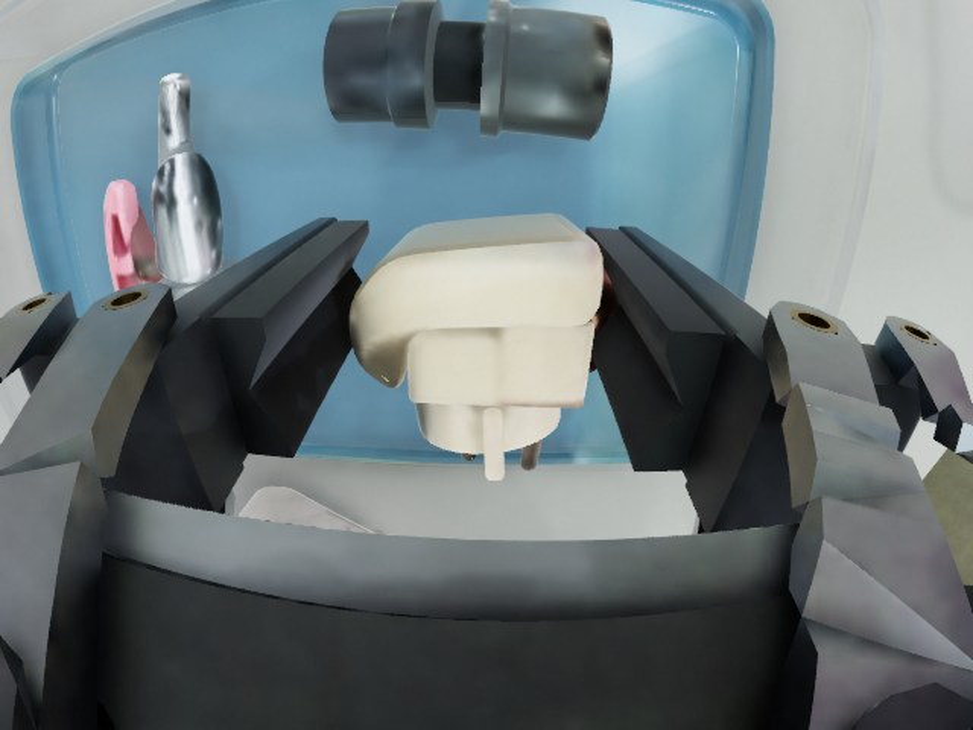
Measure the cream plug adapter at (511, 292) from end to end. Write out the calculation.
Physical span ~ 5.5 cm
Endpoints: (416, 416), (568, 219)
Apparent span = sqrt((568 - 416)**2 + (416 - 219)**2) = 249 px
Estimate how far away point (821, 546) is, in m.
0.02
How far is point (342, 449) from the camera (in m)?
0.17
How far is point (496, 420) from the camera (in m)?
0.10
